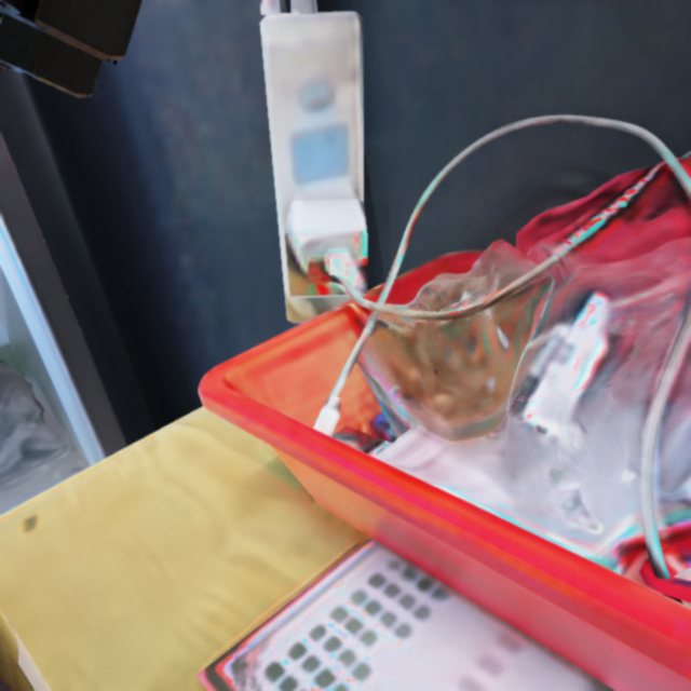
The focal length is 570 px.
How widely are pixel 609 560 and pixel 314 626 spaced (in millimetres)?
134

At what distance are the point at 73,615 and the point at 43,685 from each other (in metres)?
0.160

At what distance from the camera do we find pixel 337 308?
1.109ft

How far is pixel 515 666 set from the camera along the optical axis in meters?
0.211

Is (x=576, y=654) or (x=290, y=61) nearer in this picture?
(x=576, y=654)

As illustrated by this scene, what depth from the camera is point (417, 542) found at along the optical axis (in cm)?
23.0

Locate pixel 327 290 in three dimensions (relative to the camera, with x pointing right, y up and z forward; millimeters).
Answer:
(-10, 31, 319)

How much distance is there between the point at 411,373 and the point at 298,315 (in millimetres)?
124

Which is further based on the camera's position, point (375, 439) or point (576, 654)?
point (375, 439)

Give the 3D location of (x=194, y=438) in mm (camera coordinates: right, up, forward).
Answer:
(-106, -66, 403)

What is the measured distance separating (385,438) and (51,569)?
0.194m

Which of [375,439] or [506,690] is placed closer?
[506,690]

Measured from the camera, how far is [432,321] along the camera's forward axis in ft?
0.827

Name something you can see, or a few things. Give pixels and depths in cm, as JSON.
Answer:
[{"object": "red plastic basket", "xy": [289, 379], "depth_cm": 30.9}]

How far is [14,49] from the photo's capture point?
0.188 m

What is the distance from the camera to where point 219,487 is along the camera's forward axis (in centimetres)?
34.6

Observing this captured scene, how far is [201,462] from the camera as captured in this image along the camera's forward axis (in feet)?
1.229

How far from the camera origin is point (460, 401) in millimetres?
262
